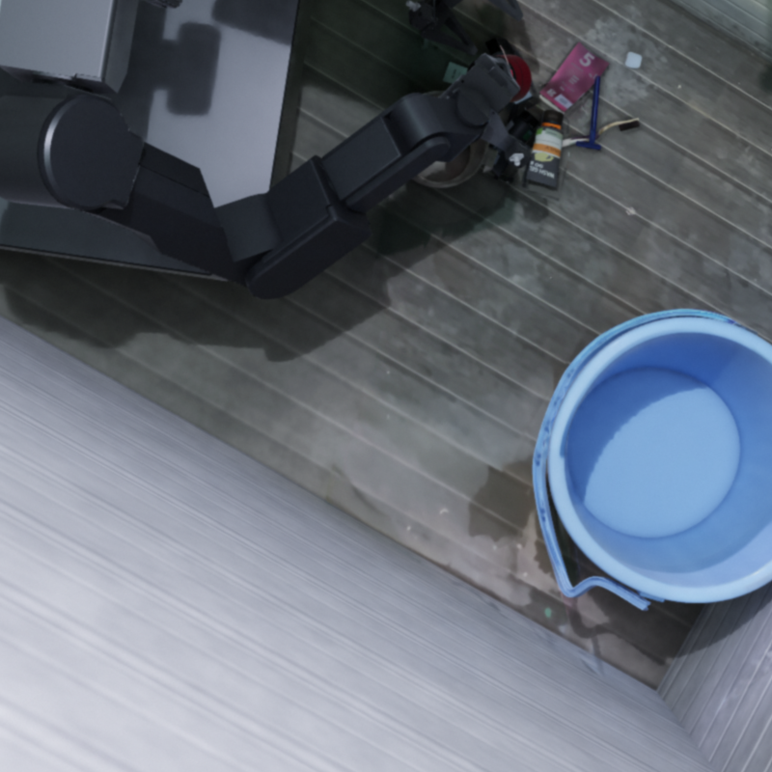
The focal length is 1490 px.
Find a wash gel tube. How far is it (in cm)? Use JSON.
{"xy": [544, 169], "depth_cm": 229.5}
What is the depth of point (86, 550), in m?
1.196
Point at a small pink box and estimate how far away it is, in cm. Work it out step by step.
Pixel: (559, 93)
Endpoints: (547, 104), (593, 55)
Size in the image = √((593 - 547)² + (104 - 55)²) = 67 px
True size ≈ 10.6 cm
Depth = focal length × true size / size in the image = 1490 × 10.6 / 67 = 235.7 cm
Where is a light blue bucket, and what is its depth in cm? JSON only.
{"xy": [679, 495], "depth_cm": 233.5}
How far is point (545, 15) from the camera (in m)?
2.339
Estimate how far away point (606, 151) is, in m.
2.344
